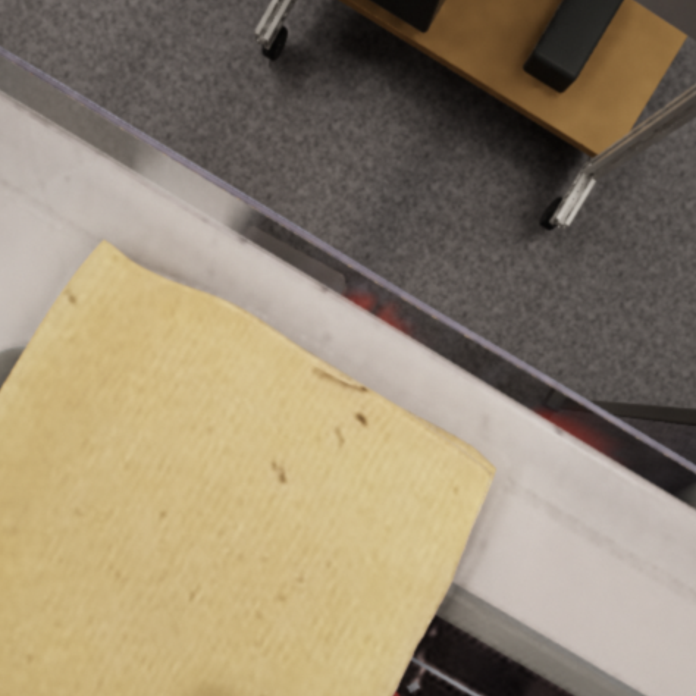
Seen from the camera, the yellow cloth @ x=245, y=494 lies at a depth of 11 centimetres.
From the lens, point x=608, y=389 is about 81 centimetres away.
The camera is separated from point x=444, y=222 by 80 centimetres.
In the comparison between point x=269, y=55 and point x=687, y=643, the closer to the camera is point x=687, y=643.
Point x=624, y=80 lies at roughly 74 centimetres from the camera.
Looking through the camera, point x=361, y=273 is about 10 centimetres away.
